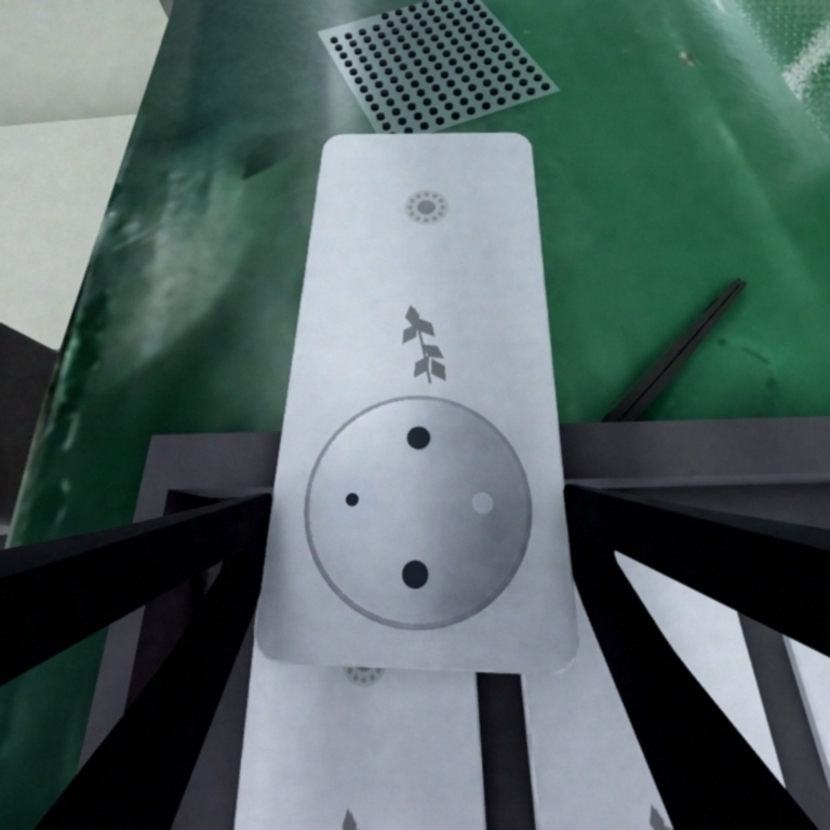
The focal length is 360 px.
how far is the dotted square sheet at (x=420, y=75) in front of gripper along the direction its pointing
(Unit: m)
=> 0.200m
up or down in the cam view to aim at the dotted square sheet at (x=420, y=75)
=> up
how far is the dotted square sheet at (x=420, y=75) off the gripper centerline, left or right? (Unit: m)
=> right: 0.003m
